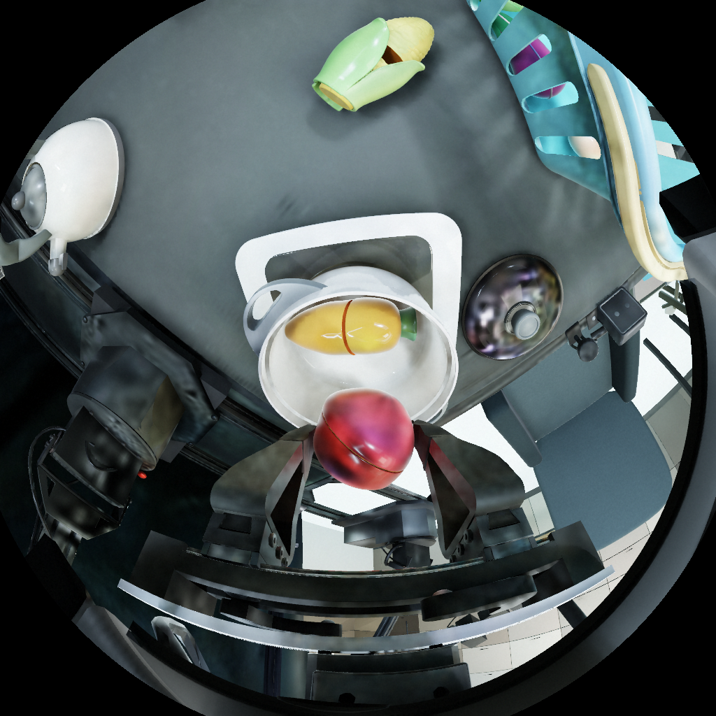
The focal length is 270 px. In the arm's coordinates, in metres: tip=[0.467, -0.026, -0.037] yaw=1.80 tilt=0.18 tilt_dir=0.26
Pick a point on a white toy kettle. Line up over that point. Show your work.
White toy kettle: at (90, 216)
Where the gripper would land: (363, 399)
Gap right in the image ≈ -0.229 m
Gap up in the image ≈ 0.144 m
Image right, in the arm's axes = (cos(yaw), sin(yaw)) = (cos(1.80), sin(1.80)) = (-0.227, 0.974)
Image up, in the arm's axes = (-sin(yaw), cos(yaw)) = (-0.974, -0.227)
Move = gap right * image right + gap up * image up = -0.229 * (-0.227, 0.974) + 0.144 * (-0.974, -0.227) = (-0.088, -0.256) m
Target = tip + move = (0.467, -0.026) + (-0.088, -0.256) = (0.379, -0.282) m
Distance to move = sqrt((-0.088)^2 + (-0.256)^2) = 0.271 m
Lined up already (within 0.02 m)? 0.271 >= 0.02, so no
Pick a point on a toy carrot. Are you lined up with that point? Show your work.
Toy carrot: at (384, 318)
Where the gripper would land: (363, 399)
Gap right in the image ≈ 0.012 m
Gap up in the image ≈ 0.047 m
Image right, in the arm's axes = (cos(yaw), sin(yaw)) = (cos(1.80), sin(1.80)) = (-0.227, 0.974)
Image up, in the arm's axes = (-sin(yaw), cos(yaw)) = (-0.974, -0.227)
Move = gap right * image right + gap up * image up = 0.012 * (-0.227, 0.974) + 0.047 * (-0.974, -0.227) = (-0.049, 0.001) m
Target = tip + move = (0.467, -0.026) + (-0.049, 0.001) = (0.418, -0.025) m
Distance to move = sqrt((-0.049)^2 + 0.001^2) = 0.049 m
Lined up (within 0.02 m)? 0.049 >= 0.02, so no
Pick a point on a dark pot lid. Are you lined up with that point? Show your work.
Dark pot lid: at (512, 303)
Where the gripper would land: (363, 399)
Gap right in the image ≈ 0.132 m
Gap up in the image ≈ 0.034 m
Image right, in the arm's axes = (cos(yaw), sin(yaw)) = (cos(1.80), sin(1.80)) = (-0.227, 0.974)
Image up, in the arm's axes = (-sin(yaw), cos(yaw)) = (-0.974, -0.227)
Move = gap right * image right + gap up * image up = 0.132 * (-0.227, 0.974) + 0.034 * (-0.974, -0.227) = (-0.063, 0.121) m
Target = tip + move = (0.467, -0.026) + (-0.063, 0.121) = (0.404, 0.095) m
Distance to move = sqrt((-0.063)^2 + 0.121^2) = 0.136 m
Lined up (within 0.02 m)? 0.136 >= 0.02, so no
